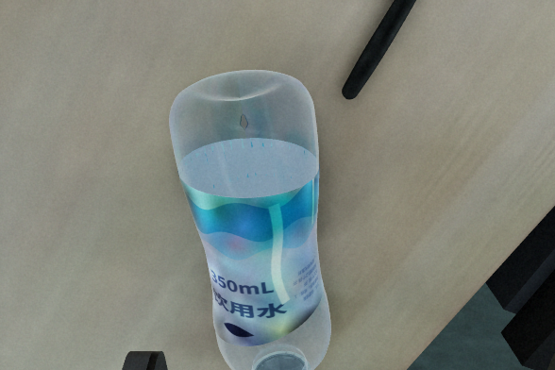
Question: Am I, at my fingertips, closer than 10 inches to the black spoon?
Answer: yep

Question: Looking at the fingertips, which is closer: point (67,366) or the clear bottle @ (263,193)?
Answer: clear bottle @ (263,193)

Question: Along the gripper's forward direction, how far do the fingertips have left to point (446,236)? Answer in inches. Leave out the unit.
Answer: 6

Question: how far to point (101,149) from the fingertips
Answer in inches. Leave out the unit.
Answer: 6

